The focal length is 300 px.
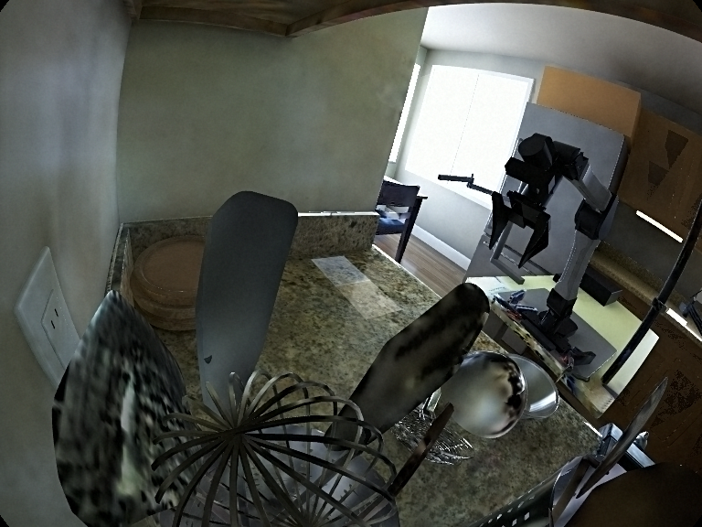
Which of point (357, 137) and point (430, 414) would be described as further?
point (357, 137)

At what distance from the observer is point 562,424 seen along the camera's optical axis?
379 millimetres

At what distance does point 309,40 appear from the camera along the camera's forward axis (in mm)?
470

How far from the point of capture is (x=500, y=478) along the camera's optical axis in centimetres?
29.0

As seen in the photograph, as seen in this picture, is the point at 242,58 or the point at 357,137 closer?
the point at 242,58

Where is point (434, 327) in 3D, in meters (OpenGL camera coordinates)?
(0.047, -0.036, -0.160)

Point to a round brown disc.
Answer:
[141, 295]

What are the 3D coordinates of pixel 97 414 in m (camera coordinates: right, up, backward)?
(-0.054, -0.032, -0.041)

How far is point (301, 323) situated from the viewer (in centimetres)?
50.0

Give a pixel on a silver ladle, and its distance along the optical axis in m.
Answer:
[501, 394], 0.146 m

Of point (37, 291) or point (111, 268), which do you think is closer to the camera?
point (37, 291)

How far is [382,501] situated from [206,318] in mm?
134

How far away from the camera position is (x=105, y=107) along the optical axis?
266 mm

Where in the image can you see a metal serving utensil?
[456, 331]

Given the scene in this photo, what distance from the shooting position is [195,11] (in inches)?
12.59

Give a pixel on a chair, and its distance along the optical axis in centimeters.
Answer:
(407,196), 227.3 centimeters

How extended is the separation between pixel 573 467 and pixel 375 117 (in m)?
0.718

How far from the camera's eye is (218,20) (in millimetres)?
352

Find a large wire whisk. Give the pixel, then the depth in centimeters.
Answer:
(230,437), 5.5 centimeters

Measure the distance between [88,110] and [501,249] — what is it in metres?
1.400

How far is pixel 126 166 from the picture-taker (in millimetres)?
412

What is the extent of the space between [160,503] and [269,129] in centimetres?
59.5
